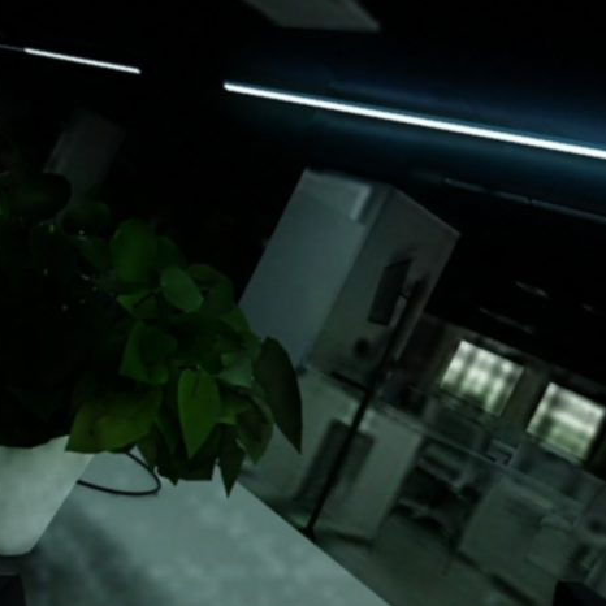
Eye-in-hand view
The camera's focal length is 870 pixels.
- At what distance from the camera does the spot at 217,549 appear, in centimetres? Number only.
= 106.2
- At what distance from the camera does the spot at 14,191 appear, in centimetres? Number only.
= 71.6
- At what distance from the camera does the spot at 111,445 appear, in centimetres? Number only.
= 62.0
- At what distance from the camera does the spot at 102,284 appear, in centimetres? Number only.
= 66.3
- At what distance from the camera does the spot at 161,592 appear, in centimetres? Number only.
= 84.0
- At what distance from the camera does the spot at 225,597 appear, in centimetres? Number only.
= 91.2
